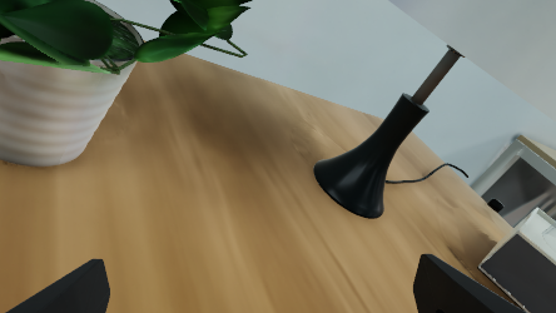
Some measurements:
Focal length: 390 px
What is the Euclidean distance from the gripper fingertips to the green plant at <43, 98>? [centimetres] Just the number.
18
Sideways, where's the point at <406, 122> compared to the fingertips? [centimetres] Just the number. Positive means right.
15
Suppose you drive the end effector forward by 20cm. Would you still come up short of the point at <406, 122>?
yes
Measured only along the gripper's pointing direction, how far away from the fingertips is the point at <75, 105>? [centimetres] Just the number.
14
Relative to the gripper, how far over to the left or right is the point at <75, 105>? [centimetres] Just the number. Positive means right.
-12
What distance separates the point at <6, 147> from the camera? [centimetres] Just the number.
25
